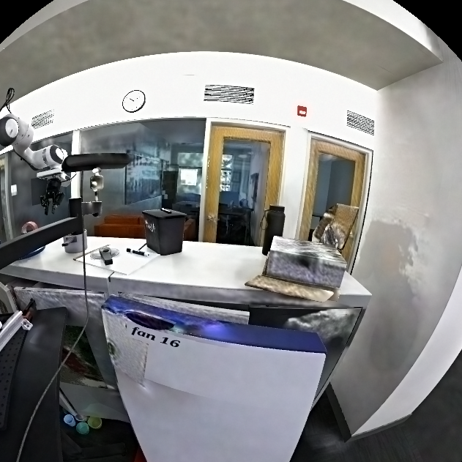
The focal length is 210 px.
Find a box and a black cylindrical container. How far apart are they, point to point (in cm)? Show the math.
Box: pixel (293, 253), depth ≈ 59.4 cm
Black cylindrical container: pixel (272, 227), depth ≈ 89.0 cm
Difference across the image ≈ 12.3 cm
Depth difference = 89.0 - 59.4 = 29.6 cm
Distance = sqrt(difference across the image^2 + depth difference^2) = sqrt(12.3^2 + 29.6^2) = 32.1 cm
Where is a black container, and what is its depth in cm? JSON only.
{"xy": [172, 233], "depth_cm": 83.6}
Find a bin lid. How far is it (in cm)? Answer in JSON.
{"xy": [157, 214], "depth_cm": 81.8}
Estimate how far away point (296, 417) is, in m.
0.48
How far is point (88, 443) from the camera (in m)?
0.77
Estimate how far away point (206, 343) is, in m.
0.49
